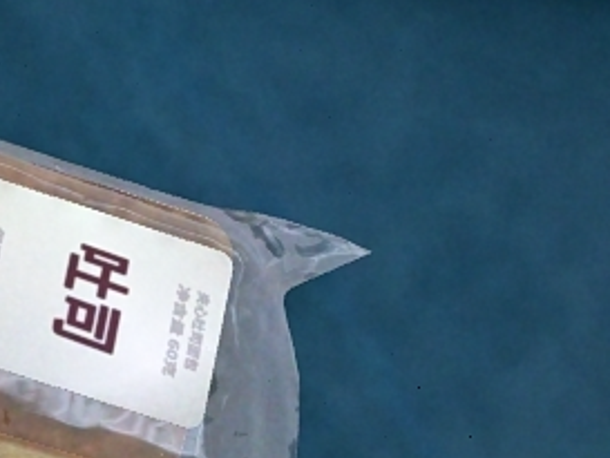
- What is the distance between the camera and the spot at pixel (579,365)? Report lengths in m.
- 1.194 metres
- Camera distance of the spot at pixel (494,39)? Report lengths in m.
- 1.214 metres
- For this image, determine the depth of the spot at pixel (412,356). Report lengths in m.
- 1.179 metres
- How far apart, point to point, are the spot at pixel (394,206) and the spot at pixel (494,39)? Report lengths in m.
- 0.058 metres
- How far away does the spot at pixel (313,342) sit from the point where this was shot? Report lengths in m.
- 1.171 metres
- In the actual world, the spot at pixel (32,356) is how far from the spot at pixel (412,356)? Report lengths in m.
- 0.127 metres
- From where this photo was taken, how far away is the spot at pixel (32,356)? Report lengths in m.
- 1.094 metres
